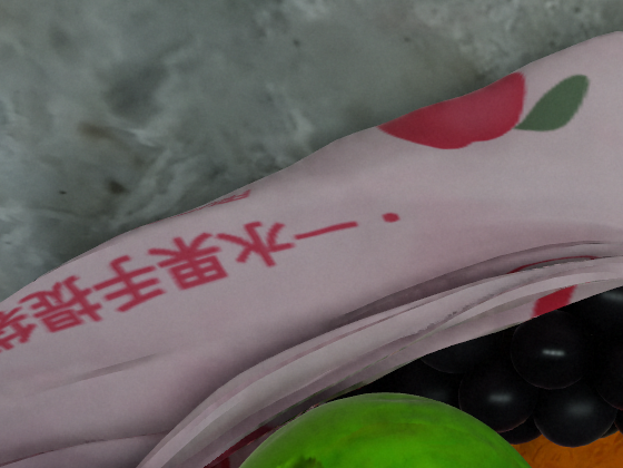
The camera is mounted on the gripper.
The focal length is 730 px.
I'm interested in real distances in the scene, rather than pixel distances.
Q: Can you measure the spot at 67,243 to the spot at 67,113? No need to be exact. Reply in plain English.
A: The distance of the spot at 67,243 from the spot at 67,113 is about 4 cm.
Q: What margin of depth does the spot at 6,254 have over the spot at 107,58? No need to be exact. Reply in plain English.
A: The difference in camera distance, the spot at 6,254 minus the spot at 107,58, is 4 cm.
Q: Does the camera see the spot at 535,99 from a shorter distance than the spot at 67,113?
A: Yep
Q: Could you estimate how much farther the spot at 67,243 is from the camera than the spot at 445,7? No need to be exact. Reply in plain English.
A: Relative to the camera, the spot at 67,243 is deeper than the spot at 445,7 by 5 cm.
